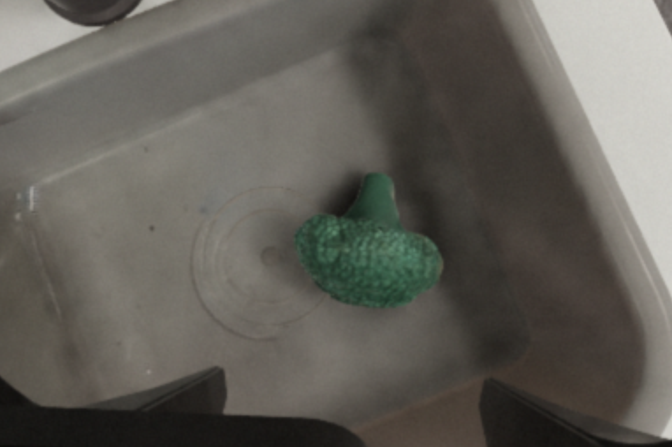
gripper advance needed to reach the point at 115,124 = 9.5 centimetres
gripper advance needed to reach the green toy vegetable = 4.2 centimetres
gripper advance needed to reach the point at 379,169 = 10.1 centimetres
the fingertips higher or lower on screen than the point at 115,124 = lower
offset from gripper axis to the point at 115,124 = left: 9.7 centimetres, then up: 3.2 centimetres
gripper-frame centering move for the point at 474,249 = right: 4.9 centimetres, then down: 1.7 centimetres
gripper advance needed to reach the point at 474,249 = 8.3 centimetres
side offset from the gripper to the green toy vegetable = right: 0.7 centimetres
